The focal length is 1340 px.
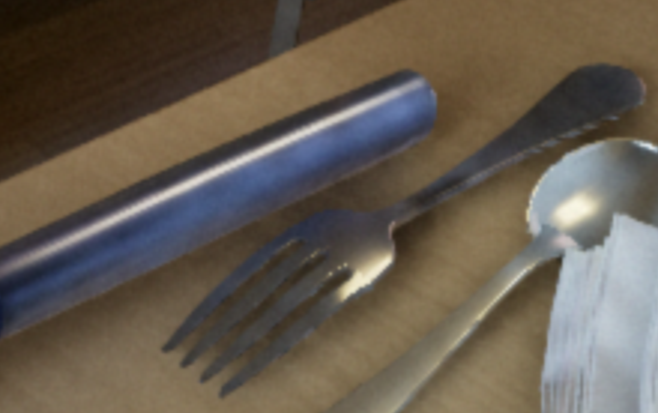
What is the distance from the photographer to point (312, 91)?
42.9cm

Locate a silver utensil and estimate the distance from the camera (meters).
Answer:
(369, 249), 0.352 meters

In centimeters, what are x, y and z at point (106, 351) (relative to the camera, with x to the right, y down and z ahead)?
(-5.5, 3.6, 32.4)

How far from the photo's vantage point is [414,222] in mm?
385

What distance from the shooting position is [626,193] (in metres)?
0.405

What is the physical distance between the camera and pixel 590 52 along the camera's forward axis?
18.76 inches

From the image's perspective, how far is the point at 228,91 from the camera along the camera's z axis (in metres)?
0.421

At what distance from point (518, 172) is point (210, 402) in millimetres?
141

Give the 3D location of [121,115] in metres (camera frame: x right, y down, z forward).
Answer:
(-0.259, -0.113, 1.666)

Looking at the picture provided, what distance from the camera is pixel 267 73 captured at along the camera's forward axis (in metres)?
0.432

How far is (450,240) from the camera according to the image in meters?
0.381

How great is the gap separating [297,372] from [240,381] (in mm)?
17

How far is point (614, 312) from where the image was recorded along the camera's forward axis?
13.06 inches
